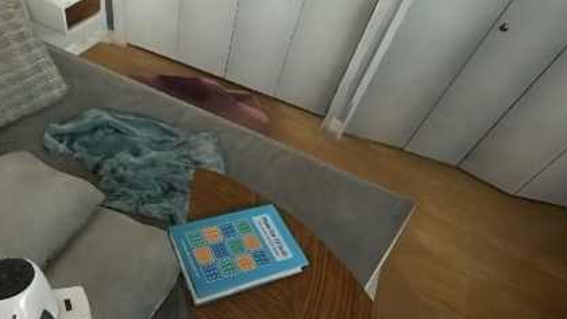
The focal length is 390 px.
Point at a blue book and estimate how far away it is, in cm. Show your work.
Pixel: (245, 258)
Endpoints: (180, 267), (289, 231)
Size in the image = sqrt((289 - 180)^2 + (267 - 231)^2) = 115 px
Actual size: about 23.8 cm
Distance = focal length * actual size / size in the image = 390 * 23.8 / 115 = 80.7 cm
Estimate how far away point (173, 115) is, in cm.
168.6
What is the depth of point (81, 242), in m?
1.07
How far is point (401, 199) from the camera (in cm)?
168.3
